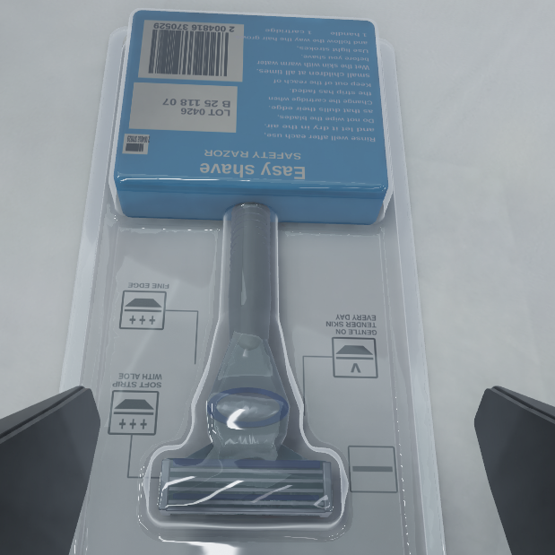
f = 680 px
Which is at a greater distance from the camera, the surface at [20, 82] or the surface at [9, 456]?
the surface at [20, 82]
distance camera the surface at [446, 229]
0.216 m
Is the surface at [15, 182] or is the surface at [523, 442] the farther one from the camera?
the surface at [15, 182]
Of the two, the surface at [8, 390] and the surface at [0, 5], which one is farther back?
the surface at [0, 5]
